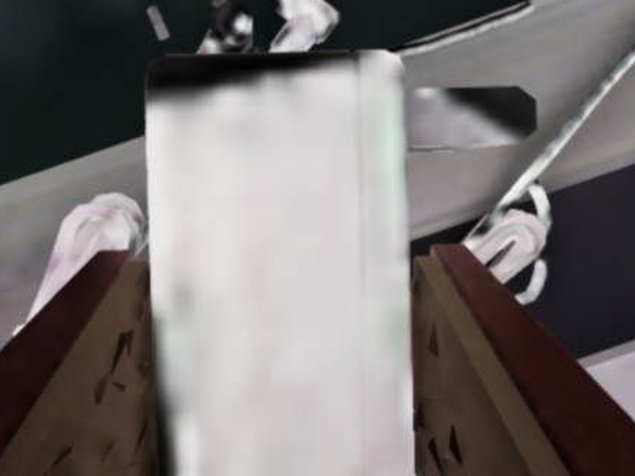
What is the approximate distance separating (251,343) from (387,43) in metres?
0.094

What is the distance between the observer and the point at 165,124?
0.060 meters

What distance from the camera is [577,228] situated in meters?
0.152

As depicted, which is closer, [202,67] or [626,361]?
[202,67]

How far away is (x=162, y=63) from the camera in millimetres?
61

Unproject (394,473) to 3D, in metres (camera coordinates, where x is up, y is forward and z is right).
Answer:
(-0.022, 0.064, 0.007)

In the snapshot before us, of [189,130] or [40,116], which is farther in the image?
[40,116]

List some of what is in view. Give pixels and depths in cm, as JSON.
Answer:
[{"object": "white adapter", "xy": [244, 408], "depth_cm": 6.3}]

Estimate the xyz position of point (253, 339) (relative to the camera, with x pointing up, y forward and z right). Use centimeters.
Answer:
(-1.0, 6.2, -0.6)

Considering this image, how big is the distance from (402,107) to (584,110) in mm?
86

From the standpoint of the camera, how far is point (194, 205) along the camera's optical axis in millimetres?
61

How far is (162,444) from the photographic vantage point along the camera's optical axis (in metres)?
0.063

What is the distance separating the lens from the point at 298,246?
6.2 centimetres

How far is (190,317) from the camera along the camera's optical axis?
62mm

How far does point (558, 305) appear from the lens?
153 mm

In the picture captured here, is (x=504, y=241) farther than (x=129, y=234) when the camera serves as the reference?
Yes
